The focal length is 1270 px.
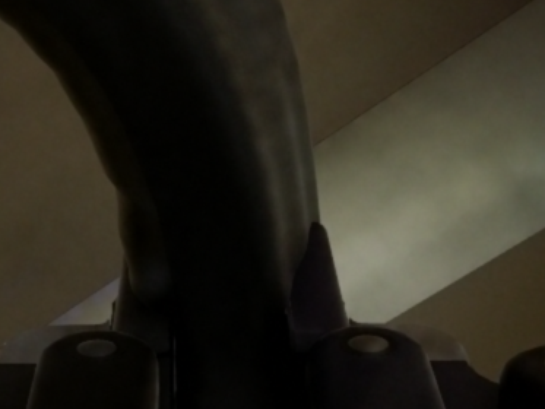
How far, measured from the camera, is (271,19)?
15.3 centimetres

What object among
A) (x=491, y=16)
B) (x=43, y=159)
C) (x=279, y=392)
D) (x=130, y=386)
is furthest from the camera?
(x=43, y=159)

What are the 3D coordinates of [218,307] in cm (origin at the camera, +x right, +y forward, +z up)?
(-0.6, 13.7, -1.1)

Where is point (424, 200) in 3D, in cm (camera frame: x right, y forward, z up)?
(7.3, 61.9, 0.2)

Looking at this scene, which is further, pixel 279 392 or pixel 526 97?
pixel 526 97

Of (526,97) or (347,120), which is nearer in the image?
(347,120)

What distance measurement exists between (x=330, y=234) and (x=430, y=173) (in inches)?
2.27

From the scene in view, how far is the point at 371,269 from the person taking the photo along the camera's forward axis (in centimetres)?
63.4

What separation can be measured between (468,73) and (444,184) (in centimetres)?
5.5

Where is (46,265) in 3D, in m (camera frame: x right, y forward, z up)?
(-0.107, 0.597, -0.029)

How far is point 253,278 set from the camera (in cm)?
13.5

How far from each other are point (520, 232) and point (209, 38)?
51.0 cm

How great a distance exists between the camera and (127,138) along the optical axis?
128 mm

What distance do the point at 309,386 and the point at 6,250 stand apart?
1.613 feet

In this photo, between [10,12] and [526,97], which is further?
[526,97]

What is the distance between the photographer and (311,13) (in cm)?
54.4

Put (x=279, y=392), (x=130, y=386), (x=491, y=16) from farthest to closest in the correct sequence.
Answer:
(x=491, y=16)
(x=279, y=392)
(x=130, y=386)

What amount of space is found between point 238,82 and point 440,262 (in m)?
0.507

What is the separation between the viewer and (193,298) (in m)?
0.136

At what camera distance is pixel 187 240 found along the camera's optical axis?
5.24 inches

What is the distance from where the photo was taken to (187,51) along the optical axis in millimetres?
125

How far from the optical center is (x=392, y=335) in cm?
12.7
